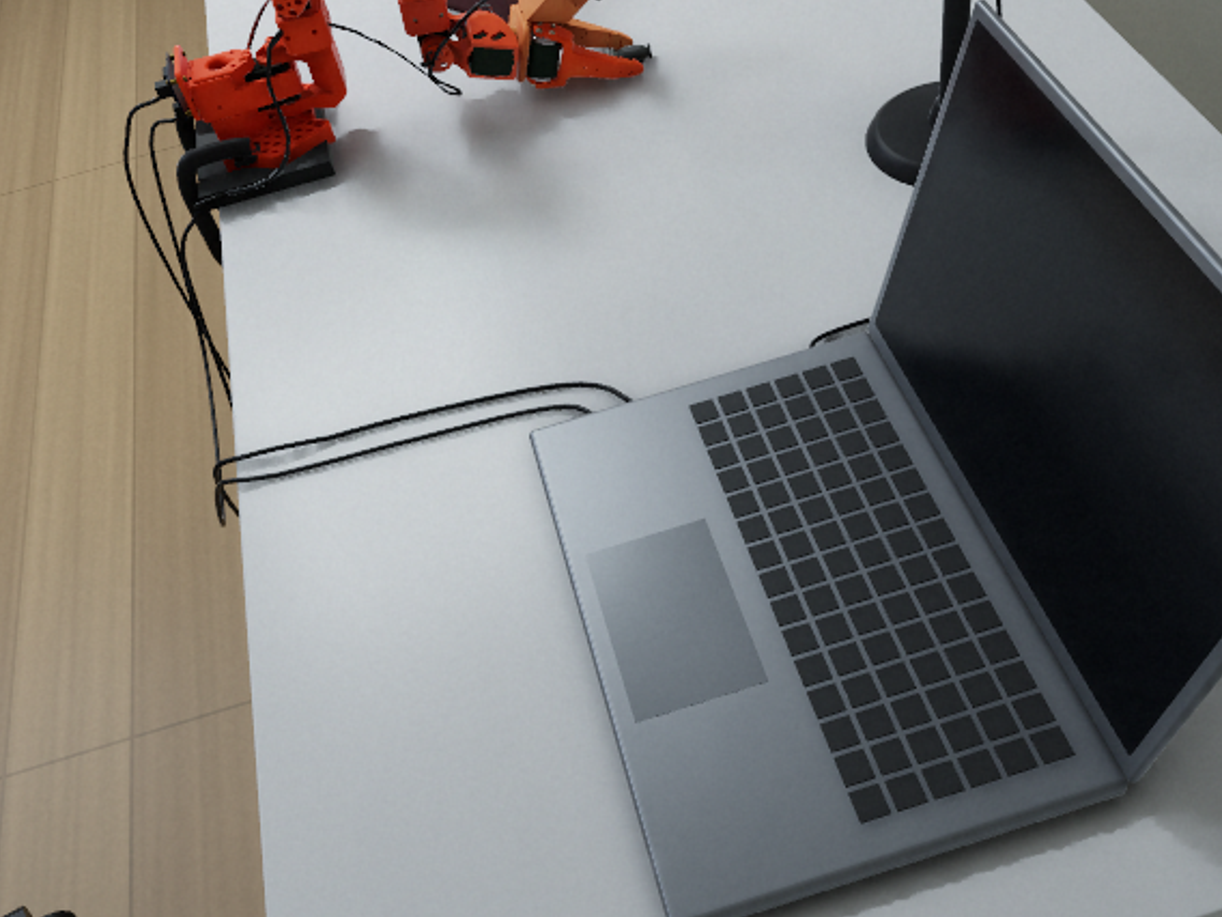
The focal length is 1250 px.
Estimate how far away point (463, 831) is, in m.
0.615
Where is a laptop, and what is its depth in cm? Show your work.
Pixel: (1145, 511)
Opposite edges: (632, 801), (1208, 244)
Size in pixels = √((1208 − 632)² + (801 − 244)²) = 801 px
True size ≈ 35.4 cm
Distance from the camera = focal length × true size ÷ size in pixels = 1250 × 35.4 ÷ 801 = 55.2 cm
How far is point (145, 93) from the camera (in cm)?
255.5
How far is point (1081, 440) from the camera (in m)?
0.576
